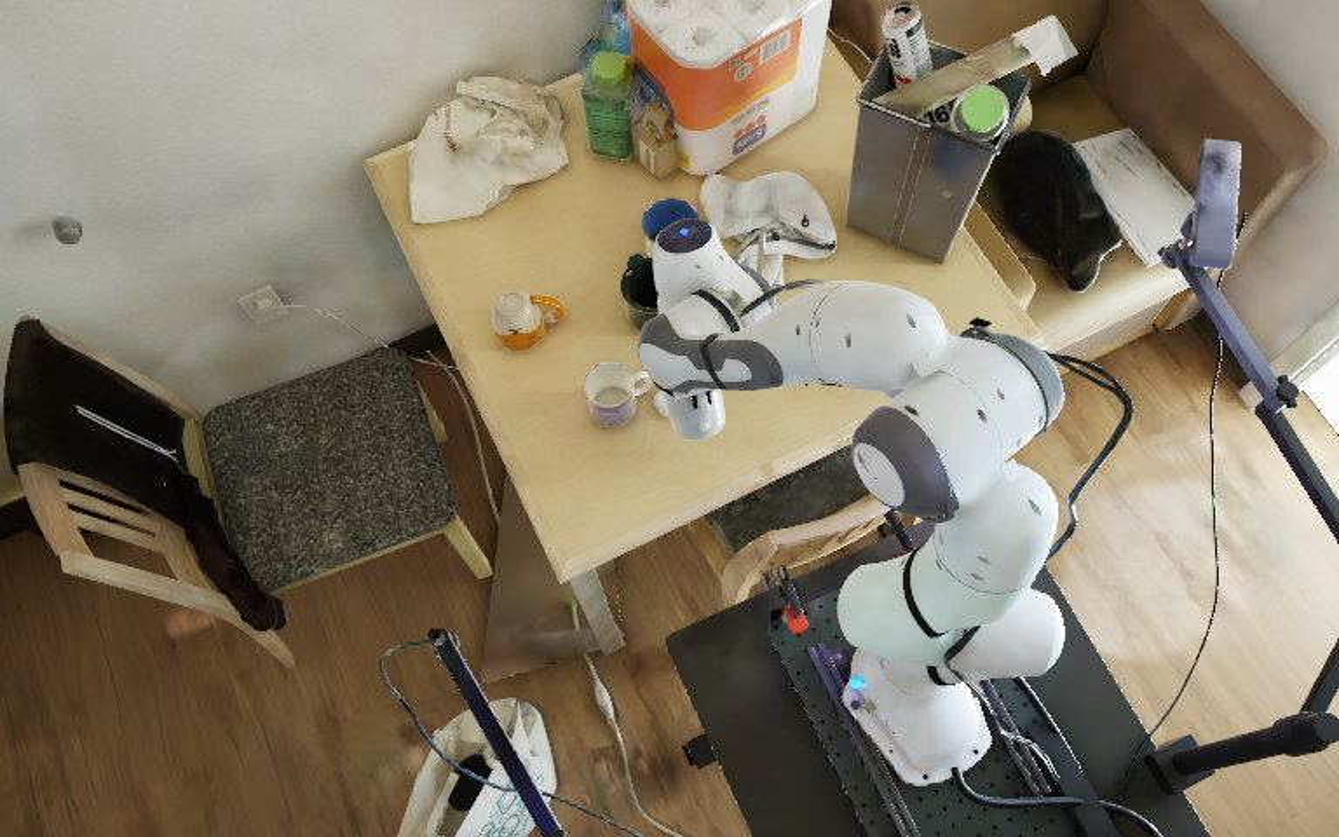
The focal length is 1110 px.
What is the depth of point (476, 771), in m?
2.20
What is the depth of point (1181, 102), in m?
2.25
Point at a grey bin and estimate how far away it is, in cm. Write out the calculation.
Pixel: (886, 143)
Edges: (858, 114), (985, 174)
Size in pixels = sqrt((985 - 858)**2 + (174 - 114)**2) = 140 px
True size ~ 20.9 cm
Depth = focal length * true size / size in pixels = 1110 * 20.9 / 140 = 165.7 cm
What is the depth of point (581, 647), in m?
2.45
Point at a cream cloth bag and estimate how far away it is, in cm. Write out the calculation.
Pixel: (515, 142)
Edges: (411, 154), (563, 141)
Size in pixels = sqrt((563 - 411)**2 + (154 - 141)**2) = 153 px
True size ~ 27.7 cm
Depth = focal length * true size / size in pixels = 1110 * 27.7 / 153 = 201.0 cm
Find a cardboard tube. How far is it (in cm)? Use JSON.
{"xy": [930, 91], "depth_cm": 163.2}
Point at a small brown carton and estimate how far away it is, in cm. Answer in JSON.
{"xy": [659, 161], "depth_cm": 194.7}
